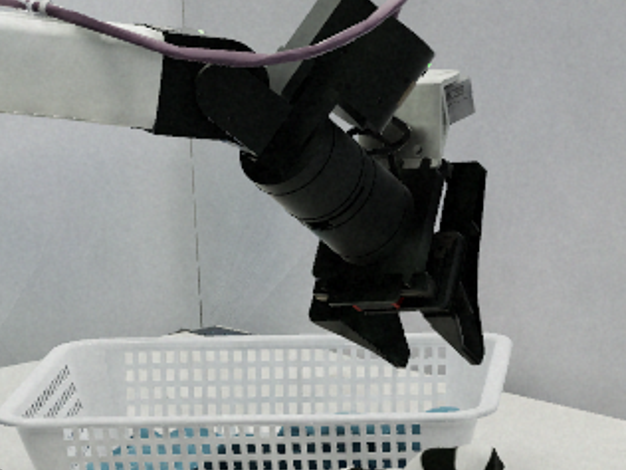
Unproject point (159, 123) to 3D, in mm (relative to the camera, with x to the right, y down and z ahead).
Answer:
(-85, -61, 1625)

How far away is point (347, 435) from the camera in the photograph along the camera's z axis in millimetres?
2004

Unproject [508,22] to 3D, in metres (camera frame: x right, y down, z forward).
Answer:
(0.166, -0.181, 2.485)

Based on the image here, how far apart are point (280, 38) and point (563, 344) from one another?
45.1 centimetres

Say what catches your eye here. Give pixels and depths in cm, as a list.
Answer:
- white plastic basket (60, 441): 203.0 cm

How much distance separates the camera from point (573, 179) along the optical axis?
2448mm

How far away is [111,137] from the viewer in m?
2.829

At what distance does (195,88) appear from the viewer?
5.322 feet

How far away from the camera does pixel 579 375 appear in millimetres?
2479

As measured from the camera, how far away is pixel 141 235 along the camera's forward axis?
2862mm

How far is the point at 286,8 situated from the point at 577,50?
400 millimetres

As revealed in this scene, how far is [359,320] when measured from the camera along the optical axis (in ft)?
5.845

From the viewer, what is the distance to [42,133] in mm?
2779
